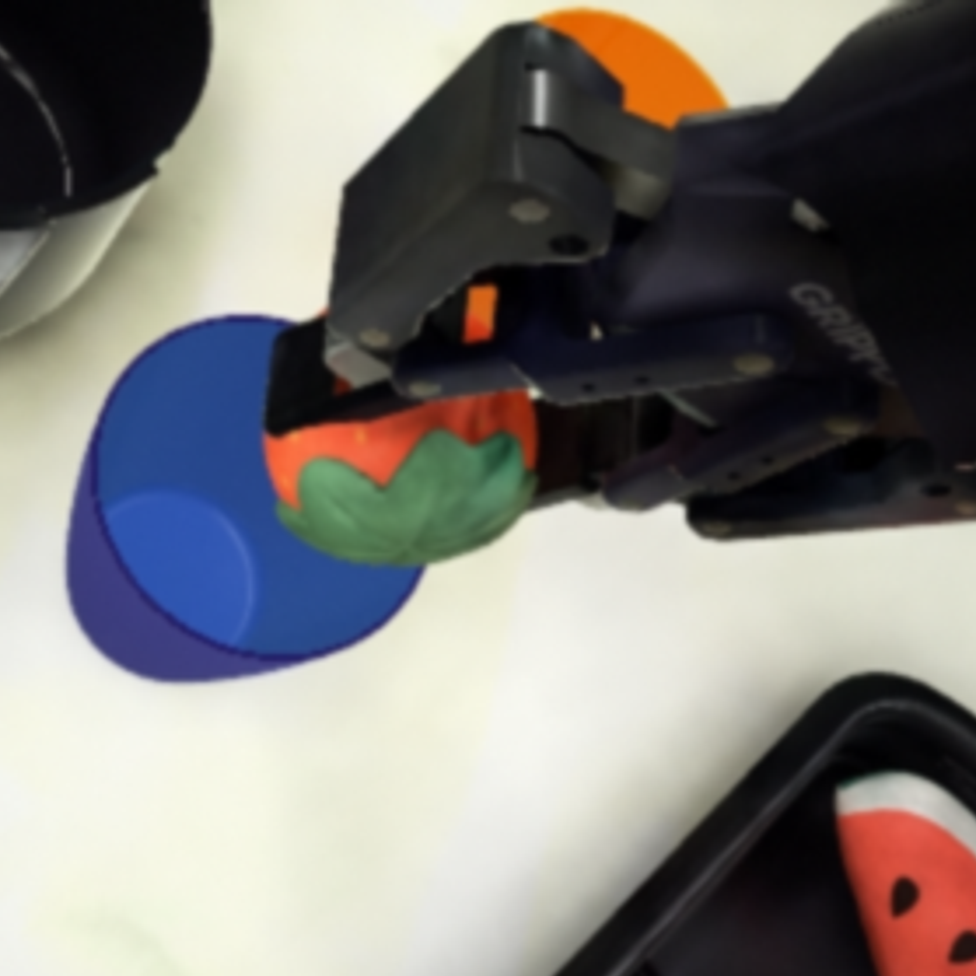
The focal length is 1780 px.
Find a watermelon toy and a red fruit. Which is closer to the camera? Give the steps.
Watermelon toy: pixel (897, 841), depth ≈ 46.6 cm
Red fruit: pixel (414, 481), depth ≈ 31.7 cm
Depths: 31.7 < 46.6
Answer: red fruit
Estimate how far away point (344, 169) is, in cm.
50.9
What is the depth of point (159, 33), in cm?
42.7
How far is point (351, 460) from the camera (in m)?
0.319
